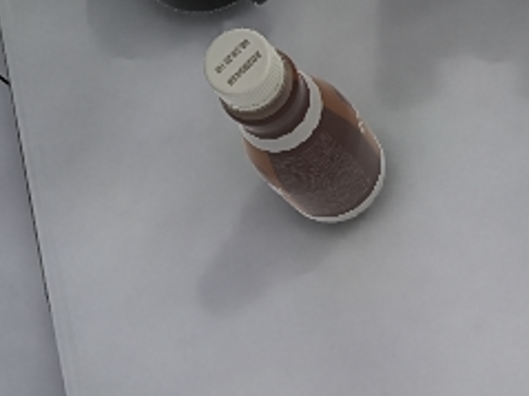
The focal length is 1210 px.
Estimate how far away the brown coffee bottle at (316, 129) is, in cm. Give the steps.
Real size ≈ 5.7 cm
Opposite edges: (265, 181), (347, 99)
Size in the image = sqrt((347 - 265)^2 + (181 - 99)^2) = 116 px
Distance = focal length * real size / size in the image = 1210 * 5.7 / 116 = 59.5 cm
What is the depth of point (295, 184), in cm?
59.8
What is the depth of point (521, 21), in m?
0.670
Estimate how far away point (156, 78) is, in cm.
71.8
